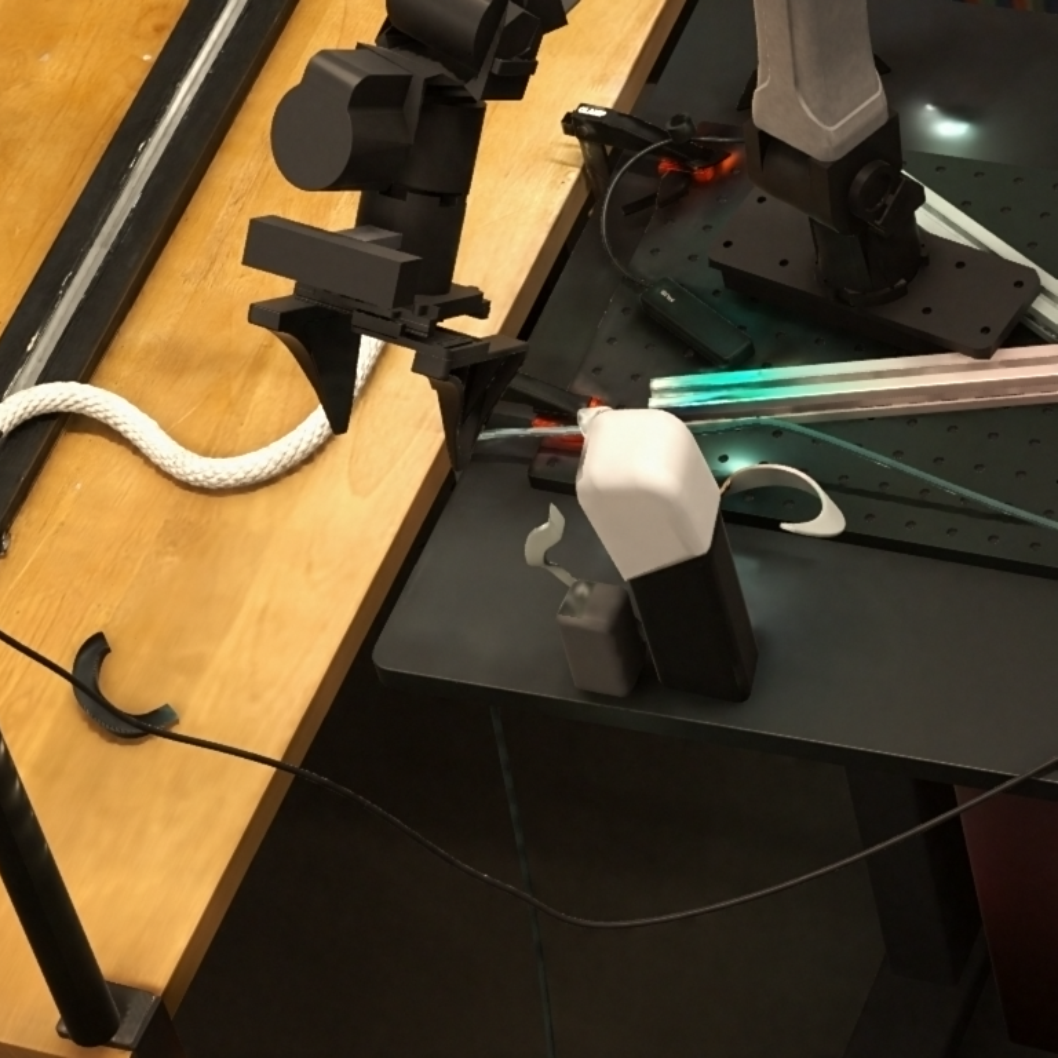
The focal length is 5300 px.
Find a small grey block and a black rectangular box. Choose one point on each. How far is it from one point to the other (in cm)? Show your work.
Small grey block: pixel (594, 619), depth ≈ 302.2 cm
Black rectangular box: pixel (741, 347), depth ≈ 319.6 cm
Difference in the image plane ≈ 18.7 cm
Depth difference = 319.6 − 302.2 = 17.4 cm
Distance = √(difference in the image plane² + depth difference²) = √(18.7² + 17.4²) = 25.5 cm
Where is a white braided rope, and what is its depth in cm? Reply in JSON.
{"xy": [280, 462], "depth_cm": 324.4}
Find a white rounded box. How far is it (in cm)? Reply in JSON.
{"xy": [650, 471], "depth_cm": 290.7}
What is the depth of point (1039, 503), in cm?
308.3
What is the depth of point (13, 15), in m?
3.579
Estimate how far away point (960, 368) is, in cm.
313.9
